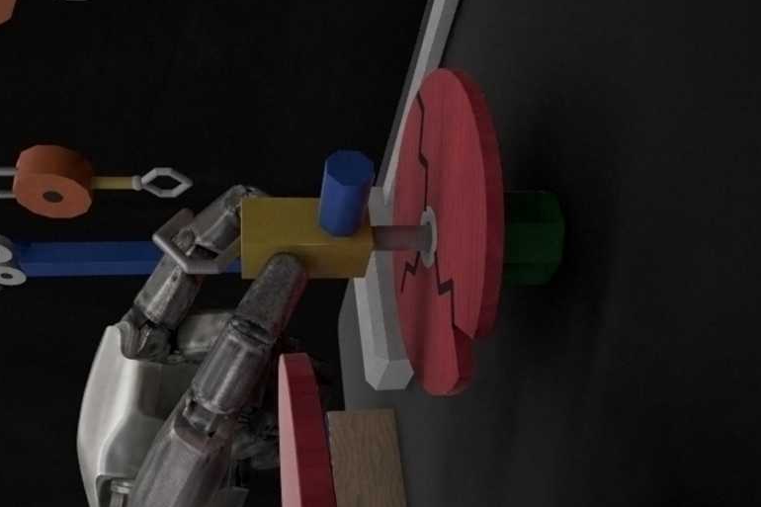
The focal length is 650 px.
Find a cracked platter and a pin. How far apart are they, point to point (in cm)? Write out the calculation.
Cracked platter: pixel (453, 288), depth ≈ 22.5 cm
Pin: pixel (355, 188), depth ≈ 21.4 cm
Gap in the image plane ≈ 4.7 cm
Depth gap = 22.5 - 21.4 = 1.1 cm
Distance = √(gap in the image plane² + depth gap²) = √(4.7² + 1.1²) = 4.8 cm
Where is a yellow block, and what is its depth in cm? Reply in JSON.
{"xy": [342, 257], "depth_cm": 24.2}
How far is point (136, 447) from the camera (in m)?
0.276
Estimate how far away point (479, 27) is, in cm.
32.5
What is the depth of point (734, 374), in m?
0.162
